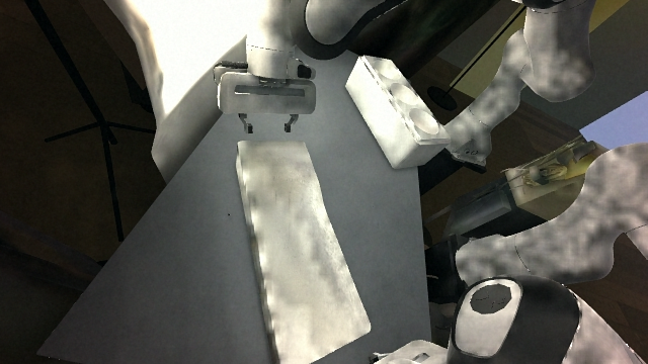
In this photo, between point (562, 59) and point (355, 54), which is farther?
point (355, 54)

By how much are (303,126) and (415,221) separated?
1.365 feet

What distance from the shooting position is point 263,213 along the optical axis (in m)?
0.40

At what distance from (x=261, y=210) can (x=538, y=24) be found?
2.363ft

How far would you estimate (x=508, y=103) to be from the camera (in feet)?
2.23

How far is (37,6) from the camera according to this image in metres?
0.58

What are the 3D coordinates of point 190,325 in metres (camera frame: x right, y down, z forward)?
(-0.204, 0.220, 0.347)

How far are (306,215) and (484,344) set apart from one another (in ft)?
1.01

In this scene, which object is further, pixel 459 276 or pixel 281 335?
pixel 459 276

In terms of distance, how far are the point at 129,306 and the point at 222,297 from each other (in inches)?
4.97

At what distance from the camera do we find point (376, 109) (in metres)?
0.73

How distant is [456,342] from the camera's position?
170mm

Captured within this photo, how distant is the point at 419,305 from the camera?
0.49 meters

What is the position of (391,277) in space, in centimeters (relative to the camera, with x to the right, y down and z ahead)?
(15.0, 21.3, 50.4)

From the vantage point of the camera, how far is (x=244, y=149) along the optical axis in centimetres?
45.5

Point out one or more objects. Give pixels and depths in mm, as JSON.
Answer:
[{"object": "white box", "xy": [392, 112], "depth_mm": 674}, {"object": "white rectangular slab", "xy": [307, 292], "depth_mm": 352}]

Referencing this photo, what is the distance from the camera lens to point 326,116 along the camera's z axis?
730 mm

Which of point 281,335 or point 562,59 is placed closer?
point 281,335
